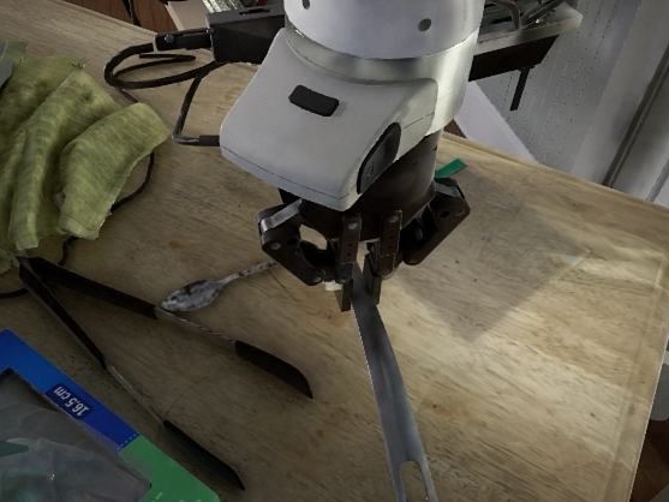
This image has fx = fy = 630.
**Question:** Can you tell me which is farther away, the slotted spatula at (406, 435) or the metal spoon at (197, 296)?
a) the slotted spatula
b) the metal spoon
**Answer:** b

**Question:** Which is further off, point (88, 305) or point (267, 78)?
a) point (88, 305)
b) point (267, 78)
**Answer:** a

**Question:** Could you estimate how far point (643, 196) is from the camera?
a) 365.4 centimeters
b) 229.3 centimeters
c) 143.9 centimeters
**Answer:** c

